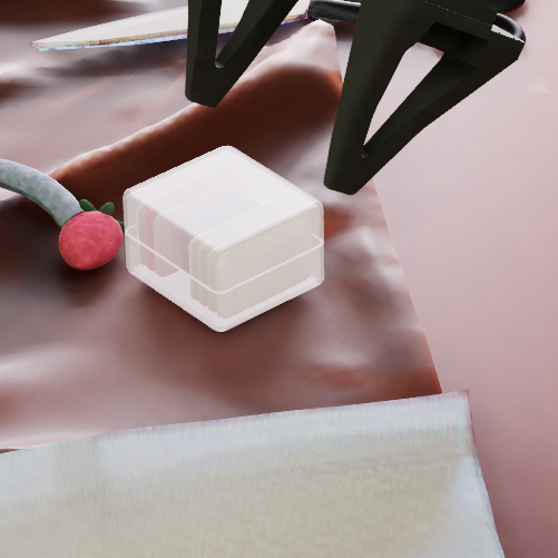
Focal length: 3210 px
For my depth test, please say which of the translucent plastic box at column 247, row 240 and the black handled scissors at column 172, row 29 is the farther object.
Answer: The black handled scissors.
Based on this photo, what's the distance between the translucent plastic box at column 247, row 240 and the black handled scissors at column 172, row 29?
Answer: 197 mm.
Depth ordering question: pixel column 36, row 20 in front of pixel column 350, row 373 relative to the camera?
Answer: No.
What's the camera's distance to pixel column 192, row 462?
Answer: 1026 mm.
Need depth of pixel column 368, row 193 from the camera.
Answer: 1183 mm.
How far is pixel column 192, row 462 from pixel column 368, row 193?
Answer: 191 mm.
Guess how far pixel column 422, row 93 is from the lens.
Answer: 1104 mm.
